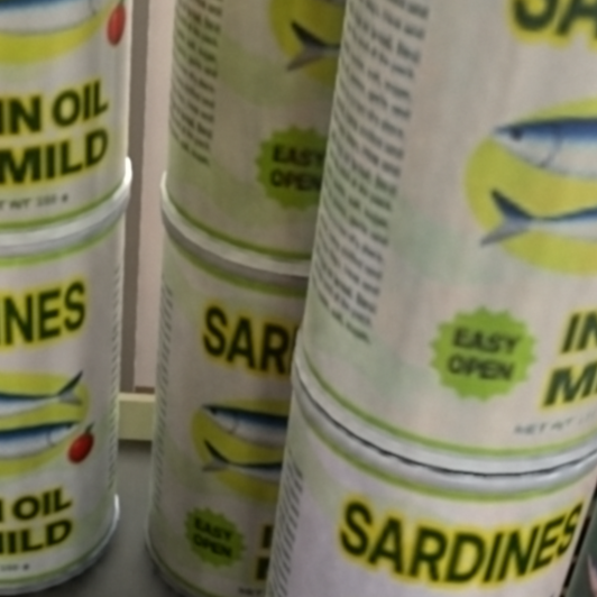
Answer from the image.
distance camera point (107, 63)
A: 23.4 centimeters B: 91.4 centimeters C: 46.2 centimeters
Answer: A
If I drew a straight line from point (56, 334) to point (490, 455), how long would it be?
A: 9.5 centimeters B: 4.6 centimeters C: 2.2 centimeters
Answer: A
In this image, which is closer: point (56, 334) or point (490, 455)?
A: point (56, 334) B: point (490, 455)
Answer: B
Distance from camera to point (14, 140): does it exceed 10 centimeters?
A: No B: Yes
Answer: B
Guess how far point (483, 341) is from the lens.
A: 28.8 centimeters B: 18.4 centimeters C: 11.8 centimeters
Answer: B
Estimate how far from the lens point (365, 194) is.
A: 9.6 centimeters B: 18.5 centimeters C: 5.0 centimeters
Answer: B
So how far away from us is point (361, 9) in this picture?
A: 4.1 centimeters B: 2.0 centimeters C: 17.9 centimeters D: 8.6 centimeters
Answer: C
